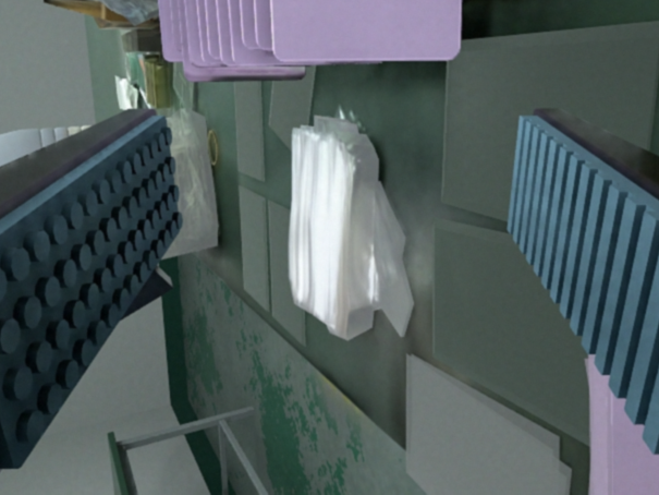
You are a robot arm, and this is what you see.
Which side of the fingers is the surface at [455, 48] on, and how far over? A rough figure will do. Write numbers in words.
right by three centimetres
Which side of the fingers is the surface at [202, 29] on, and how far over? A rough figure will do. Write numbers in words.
left by six centimetres
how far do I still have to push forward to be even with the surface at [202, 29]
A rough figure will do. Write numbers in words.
fourteen centimetres
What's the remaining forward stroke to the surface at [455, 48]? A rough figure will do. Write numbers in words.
seven centimetres
